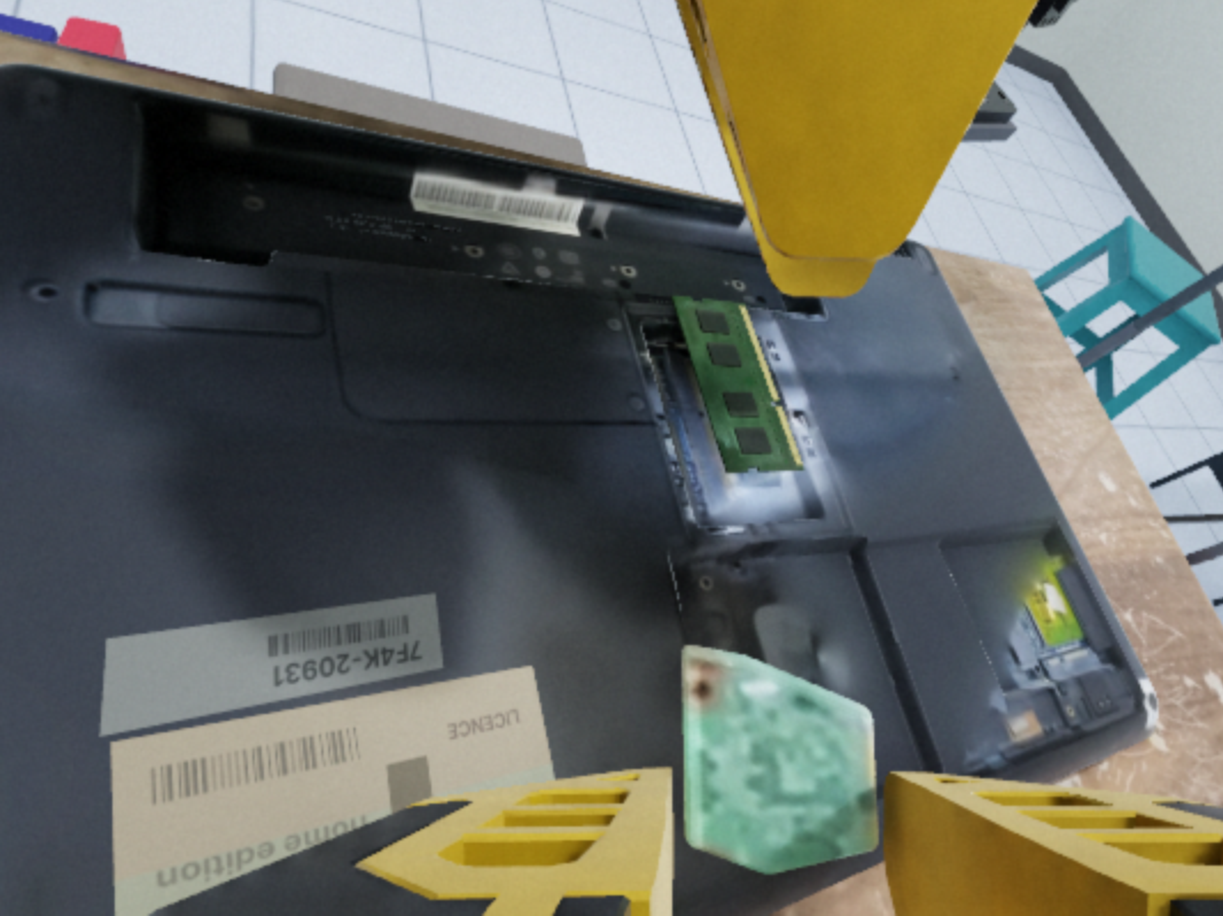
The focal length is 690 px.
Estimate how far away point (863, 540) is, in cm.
22.5
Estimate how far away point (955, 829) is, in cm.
6.8
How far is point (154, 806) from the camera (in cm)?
11.7
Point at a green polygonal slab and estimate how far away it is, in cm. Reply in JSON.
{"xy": [806, 763], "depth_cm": 9.3}
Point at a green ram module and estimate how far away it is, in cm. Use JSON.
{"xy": [749, 416], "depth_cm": 22.4}
